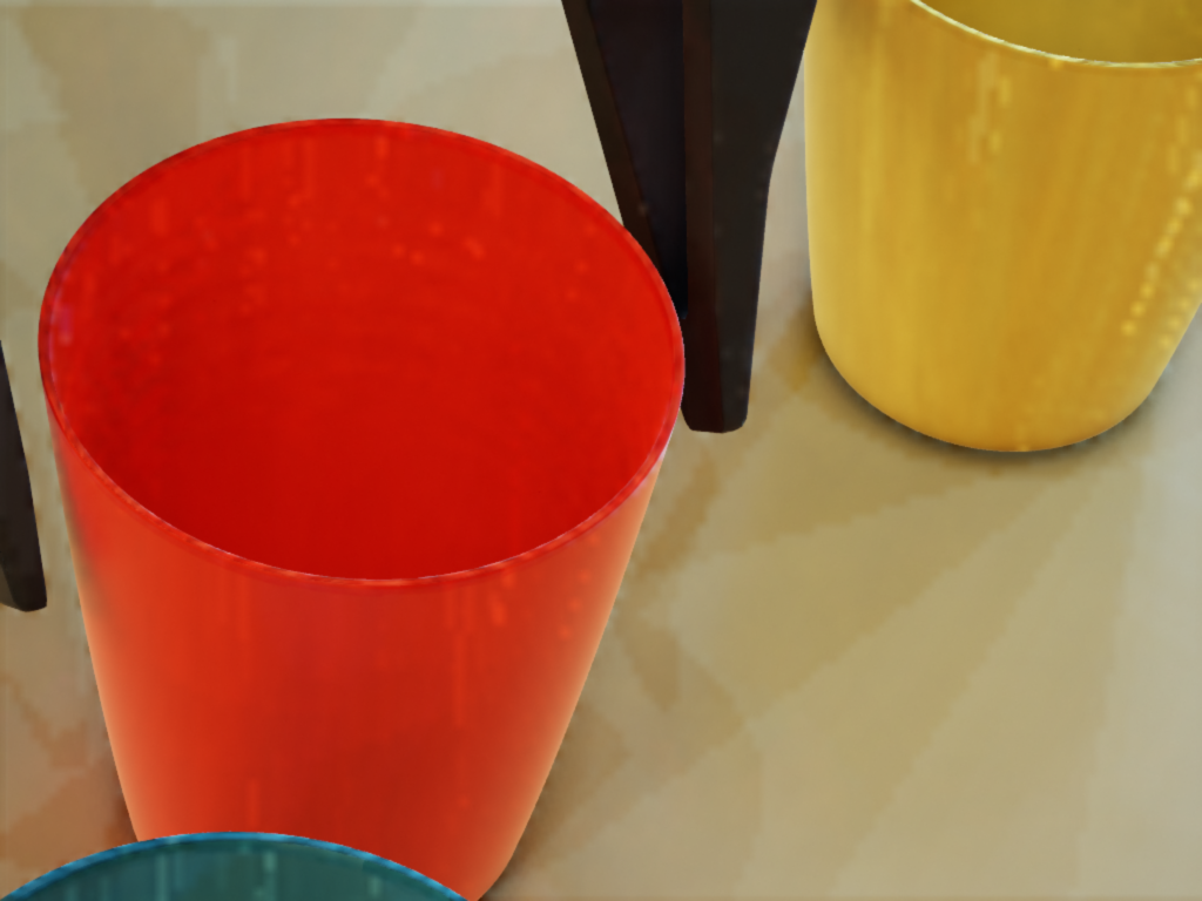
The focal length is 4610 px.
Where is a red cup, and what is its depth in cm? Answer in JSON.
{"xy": [278, 467], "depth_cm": 60.3}
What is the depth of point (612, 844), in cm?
60.7
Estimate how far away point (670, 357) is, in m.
0.549
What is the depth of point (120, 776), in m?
0.587
